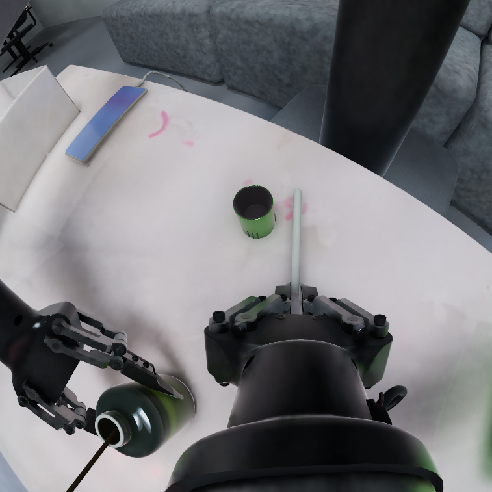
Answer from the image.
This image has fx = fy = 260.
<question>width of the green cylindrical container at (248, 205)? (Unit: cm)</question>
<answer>3.3 cm</answer>
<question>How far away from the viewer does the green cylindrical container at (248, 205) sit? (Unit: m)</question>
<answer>0.253 m</answer>
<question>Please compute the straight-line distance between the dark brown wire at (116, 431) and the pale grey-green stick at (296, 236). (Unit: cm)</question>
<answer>21.8 cm</answer>
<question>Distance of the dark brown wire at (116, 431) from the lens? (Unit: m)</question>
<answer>0.122 m</answer>
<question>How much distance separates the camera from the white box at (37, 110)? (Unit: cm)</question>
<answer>26.1 cm</answer>
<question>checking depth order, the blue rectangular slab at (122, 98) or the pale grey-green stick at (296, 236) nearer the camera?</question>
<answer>the pale grey-green stick</answer>
